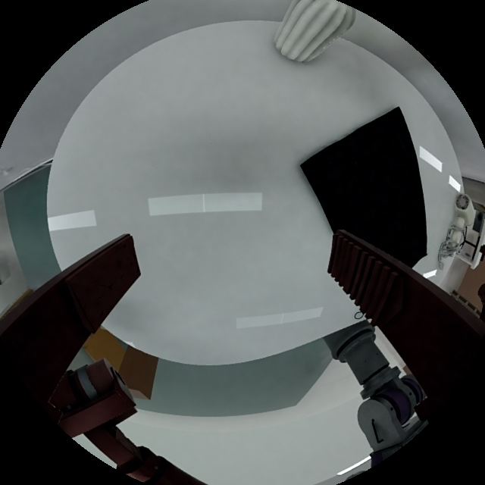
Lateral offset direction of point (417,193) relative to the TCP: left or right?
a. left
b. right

b. right

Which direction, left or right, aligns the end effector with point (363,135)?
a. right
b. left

a. right

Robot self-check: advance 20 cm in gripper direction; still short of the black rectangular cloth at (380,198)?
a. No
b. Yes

a. No

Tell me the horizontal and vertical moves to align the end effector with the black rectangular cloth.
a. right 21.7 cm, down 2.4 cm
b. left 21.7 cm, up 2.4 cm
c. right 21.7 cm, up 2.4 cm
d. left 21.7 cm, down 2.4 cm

c. right 21.7 cm, up 2.4 cm

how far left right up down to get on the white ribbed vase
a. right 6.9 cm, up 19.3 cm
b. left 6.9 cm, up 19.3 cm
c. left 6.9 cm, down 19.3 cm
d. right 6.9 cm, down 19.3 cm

a. right 6.9 cm, up 19.3 cm

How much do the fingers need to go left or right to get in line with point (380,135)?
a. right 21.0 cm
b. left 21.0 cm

a. right 21.0 cm

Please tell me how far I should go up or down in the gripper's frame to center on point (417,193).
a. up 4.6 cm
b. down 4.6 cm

a. up 4.6 cm

